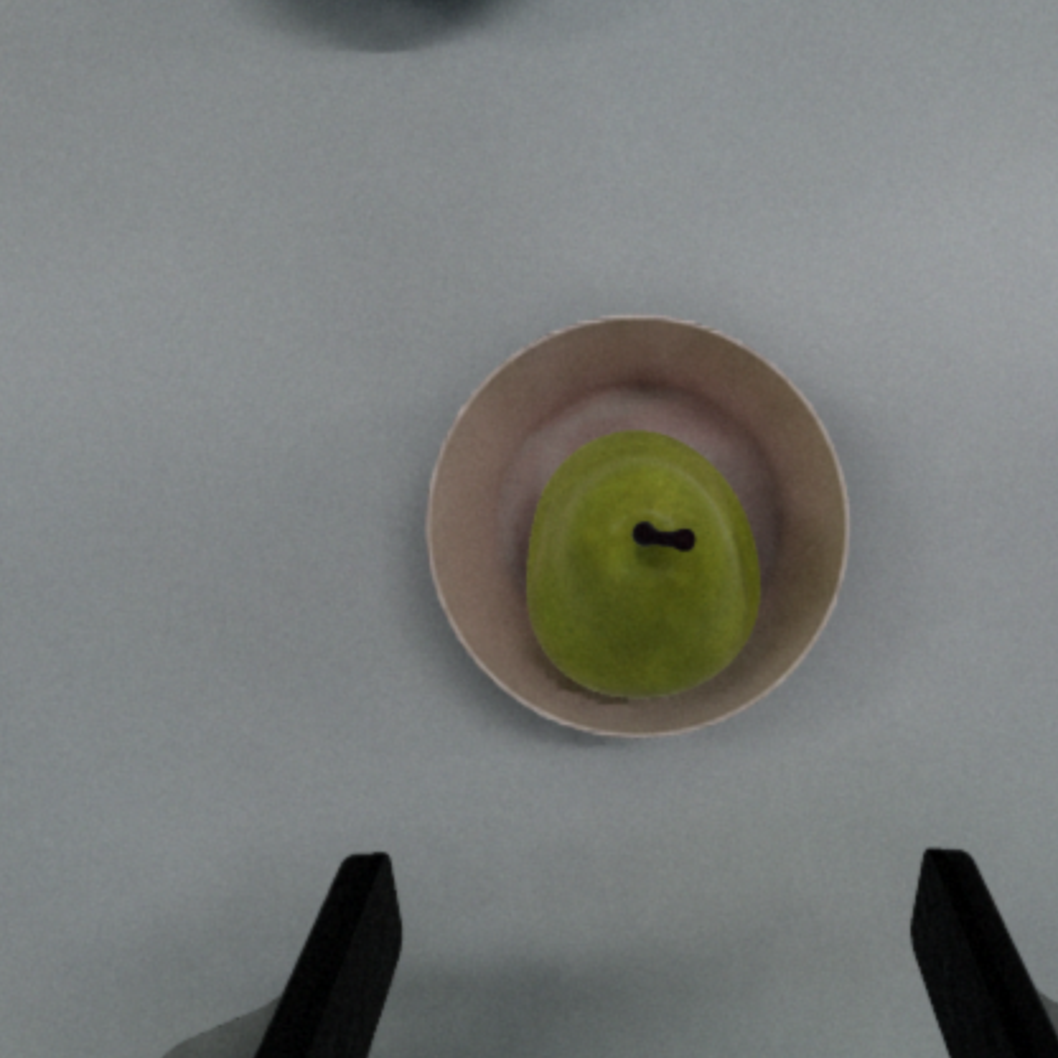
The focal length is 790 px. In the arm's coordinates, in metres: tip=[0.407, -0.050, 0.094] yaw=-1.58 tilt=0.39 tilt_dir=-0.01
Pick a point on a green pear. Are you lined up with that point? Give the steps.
Green pear: at (624, 573)
Where the gripper would land: (653, 701)
Offset right in the picture ≈ -0.007 m
Offset up in the picture ≈ 0.043 m
Picture right, in the arm's axes = (cos(yaw), sin(yaw)) = (cos(-1.58), sin(-1.58)) = (-0.009, -1.000)
Picture up, in the arm's axes = (-sin(yaw), cos(yaw)) = (1.000, -0.009)
Move = offset right × picture right + offset up × picture up = -0.007 × (-0.009, -1.000) + 0.043 × (1.000, -0.009) = (0.043, 0.007) m
Target = tip + move = (0.407, -0.050) + (0.043, 0.007) = (0.450, -0.043) m
Distance to move = √(0.043² + 0.007²) = 0.044 m
Lined up (within 0.02 m)? 0.044 ≥ 0.02, so no
